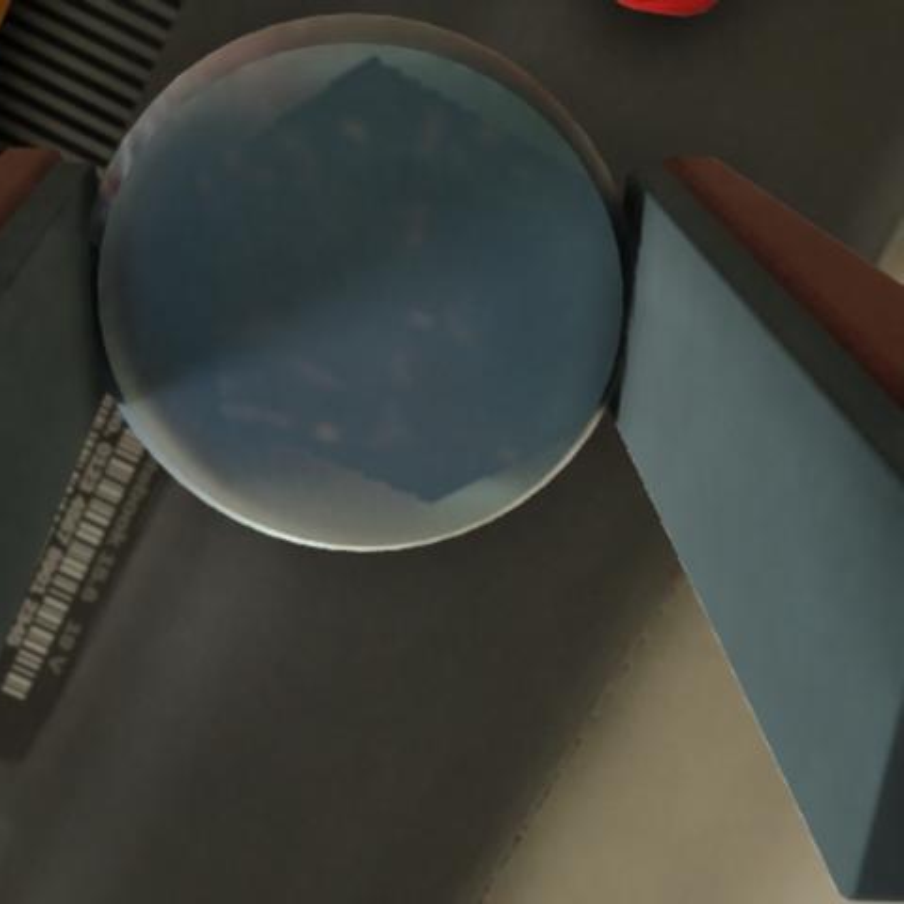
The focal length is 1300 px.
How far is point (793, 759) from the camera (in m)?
0.064
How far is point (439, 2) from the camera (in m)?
0.145
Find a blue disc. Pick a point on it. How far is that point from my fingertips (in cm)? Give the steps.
Where the fingertips would meet: at (357, 278), depth ≈ 10.8 cm
Blue disc: at (407, 243), depth ≈ 9.8 cm
Ahead = object depth − fingertip depth = 9.8 − 10.8 = -1.0 cm
Right of the fingertips ≈ 0.3 cm
Down from the fingertips ≈ -0.1 cm
Total distance = √(ahead² + right² + down²) = √((-1.0)² + 0.3² + (-0.1)²) = 1.0 cm
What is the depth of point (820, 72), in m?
0.146
